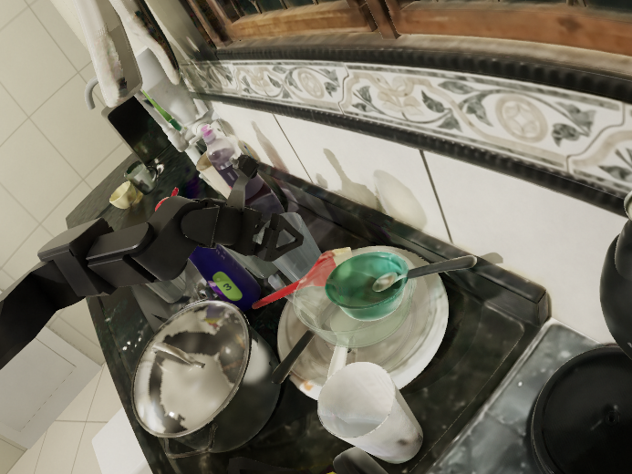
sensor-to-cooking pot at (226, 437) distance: 22.5in.
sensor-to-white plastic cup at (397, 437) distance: 17.0in.
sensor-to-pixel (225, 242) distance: 24.4in.
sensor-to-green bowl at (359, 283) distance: 25.9in.
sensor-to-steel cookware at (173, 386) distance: 22.2in.
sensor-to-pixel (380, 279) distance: 25.4in.
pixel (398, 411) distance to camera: 16.4in.
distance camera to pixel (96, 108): 81.4in.
